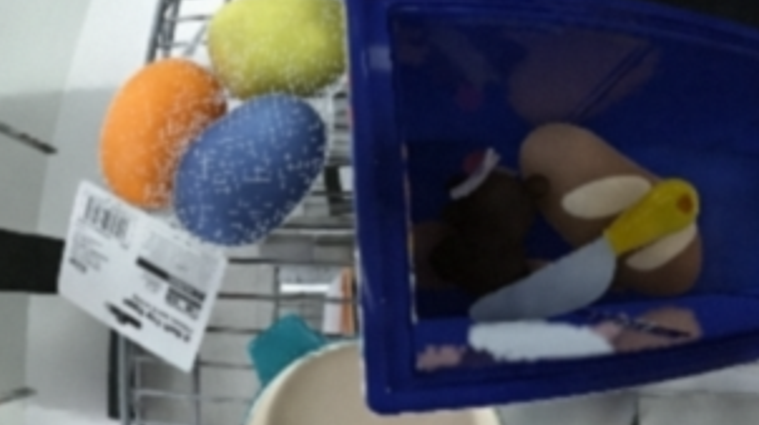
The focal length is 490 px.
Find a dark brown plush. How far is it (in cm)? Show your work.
Pixel: (491, 227)
Endpoints: (440, 212), (527, 233)
Apparent span = √((527 - 440)² + (233 - 212)²) = 89 px
Actual span ≈ 4.4 cm
Distance from the camera = focal length · actual span / apparent span = 490 · 4.4 / 89 = 24.2 cm
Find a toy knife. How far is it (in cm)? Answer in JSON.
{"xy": [549, 287], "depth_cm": 21.8}
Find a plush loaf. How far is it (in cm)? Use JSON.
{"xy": [586, 194], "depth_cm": 21.6}
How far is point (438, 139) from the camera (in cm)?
25.8
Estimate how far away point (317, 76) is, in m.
0.235
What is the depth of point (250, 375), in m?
0.998
